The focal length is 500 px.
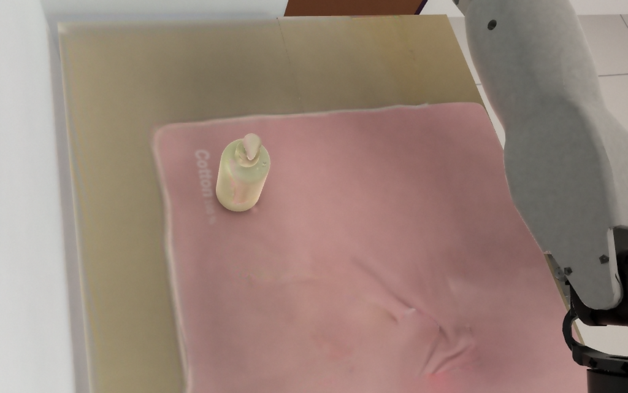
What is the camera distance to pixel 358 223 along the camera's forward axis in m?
0.86

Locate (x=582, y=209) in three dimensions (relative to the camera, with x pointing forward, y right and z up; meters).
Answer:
(0.403, 0.218, -0.011)

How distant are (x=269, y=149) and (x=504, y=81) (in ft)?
1.56

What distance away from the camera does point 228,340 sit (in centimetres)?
72.8

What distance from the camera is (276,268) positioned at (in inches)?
31.09

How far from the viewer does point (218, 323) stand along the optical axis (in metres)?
0.73

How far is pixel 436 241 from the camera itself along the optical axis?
0.88m

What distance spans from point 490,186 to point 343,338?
42.7 cm

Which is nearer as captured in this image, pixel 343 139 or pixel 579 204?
pixel 579 204

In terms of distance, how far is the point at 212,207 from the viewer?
80.3cm

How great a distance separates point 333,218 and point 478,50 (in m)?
0.41

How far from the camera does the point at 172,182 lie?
31.60 inches

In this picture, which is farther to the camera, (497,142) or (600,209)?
(497,142)

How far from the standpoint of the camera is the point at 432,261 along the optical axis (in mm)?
866

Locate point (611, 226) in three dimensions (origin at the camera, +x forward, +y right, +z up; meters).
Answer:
(0.385, 0.230, -0.023)

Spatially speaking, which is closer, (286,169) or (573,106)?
(573,106)

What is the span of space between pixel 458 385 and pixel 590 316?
1.401 ft
